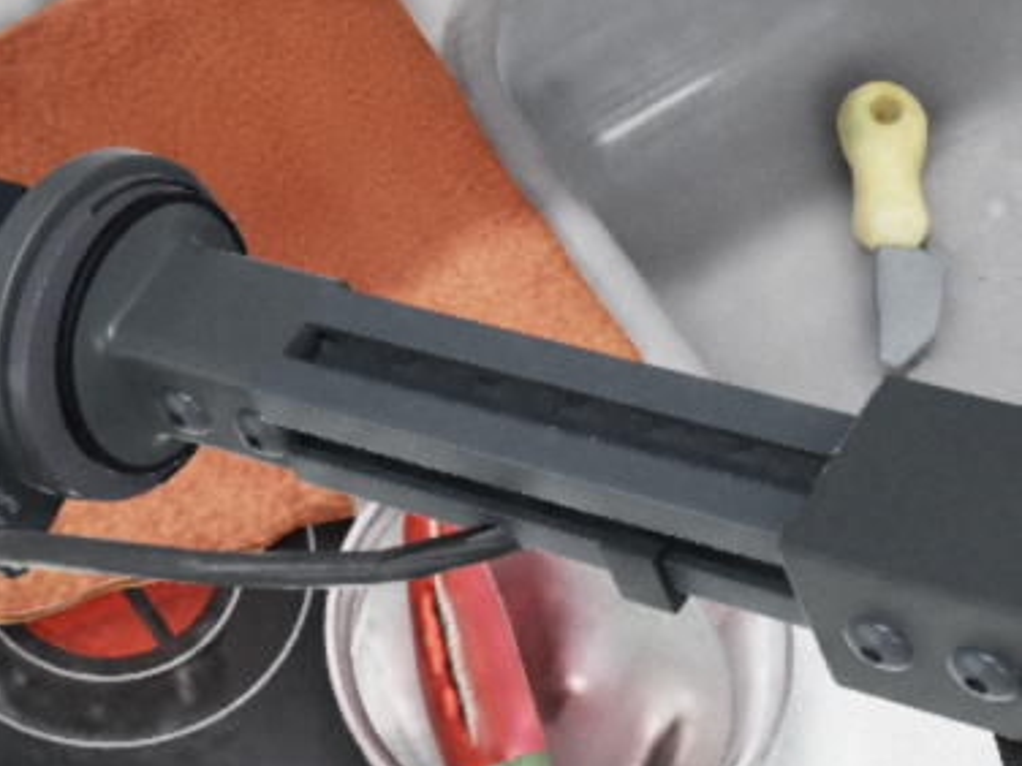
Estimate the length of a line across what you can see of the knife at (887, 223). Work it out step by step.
Actual span ≈ 1.7 cm
Edges: (854, 229), (926, 217)
Apparent span = √((926 − 854)² + (229 − 217)²) = 73 px
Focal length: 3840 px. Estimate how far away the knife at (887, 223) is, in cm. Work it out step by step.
Depth = focal length × actual span / apparent span = 3840 × 1.7 / 73 = 89.4 cm
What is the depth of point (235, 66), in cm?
87.0
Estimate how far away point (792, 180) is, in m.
0.934
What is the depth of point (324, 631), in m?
0.822
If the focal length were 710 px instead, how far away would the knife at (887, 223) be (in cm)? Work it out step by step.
Depth = focal length × actual span / apparent span = 710 × 1.7 / 73 = 16.5 cm
